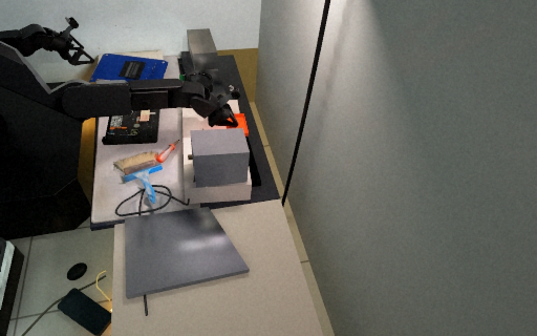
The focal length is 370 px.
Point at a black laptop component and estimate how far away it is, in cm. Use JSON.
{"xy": [136, 68], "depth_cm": 145.0}
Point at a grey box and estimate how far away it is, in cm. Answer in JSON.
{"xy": [219, 166], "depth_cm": 101.0}
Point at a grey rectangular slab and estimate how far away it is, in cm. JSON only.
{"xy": [180, 251], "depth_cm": 98.0}
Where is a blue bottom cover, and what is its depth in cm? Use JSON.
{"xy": [114, 64], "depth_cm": 145.5}
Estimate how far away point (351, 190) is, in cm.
91.7
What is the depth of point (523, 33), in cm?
42.1
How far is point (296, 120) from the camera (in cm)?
127.7
